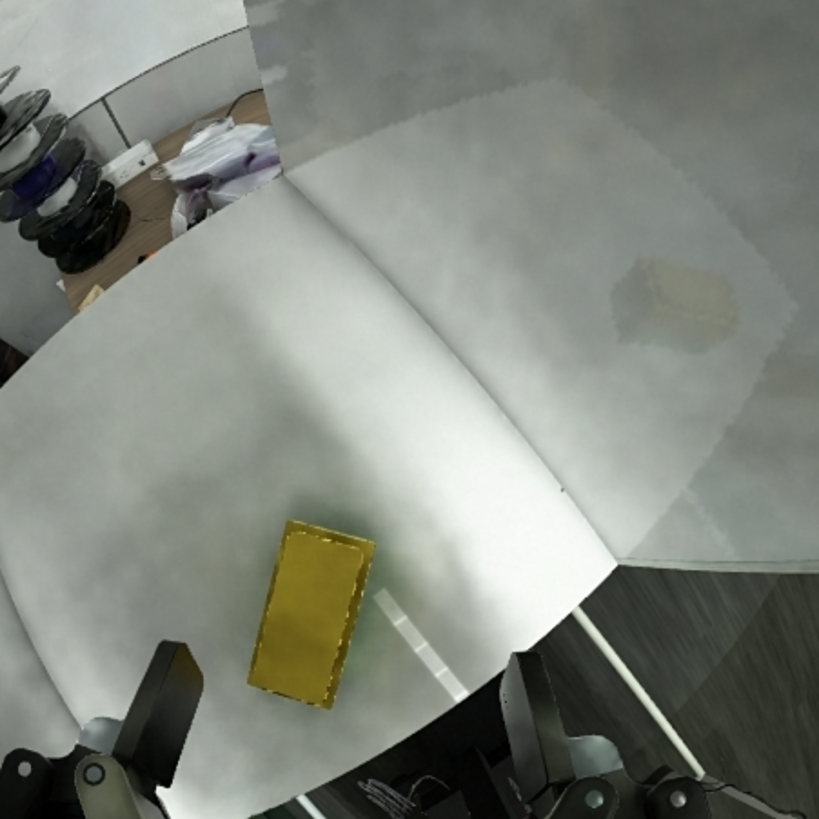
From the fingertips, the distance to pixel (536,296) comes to 11.4 cm.
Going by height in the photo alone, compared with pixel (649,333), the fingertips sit lower.
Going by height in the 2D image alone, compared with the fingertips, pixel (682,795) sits lower.
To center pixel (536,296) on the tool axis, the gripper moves 5.6 cm right and 8.7 cm up.
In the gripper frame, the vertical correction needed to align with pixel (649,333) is 8.4 cm up.
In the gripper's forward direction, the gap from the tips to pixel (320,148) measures 13.2 cm.
